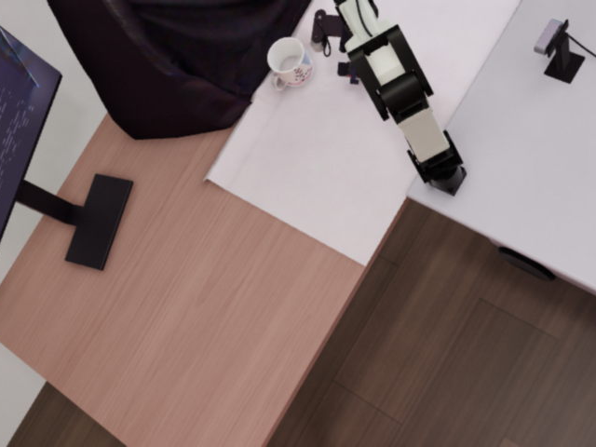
Taking depth into account, the surface at [545, 338] and the coffee cup @ [305, 71] are 3 feet apart.
The depth of the surface at [412, 208] exceeds that of the surface at [258, 182] by 2 feet.
The coffee cup @ [305, 71] appears at a camera distance of 5 feet.
The distance separating the surface at [412, 208] and the screen @ [7, 103] is roughly 4 feet.
Of the two, the surface at [112, 134] and the surface at [123, 438], the one nearest the camera is the surface at [123, 438].
Measured from the camera, the screen @ [7, 103] is 5 feet away.
Looking at the surface at [545, 338] and the surface at [10, 83], the one further back is the surface at [545, 338].
distance from the surface at [123, 438] to the surface at [112, 134] is roughly 2 feet
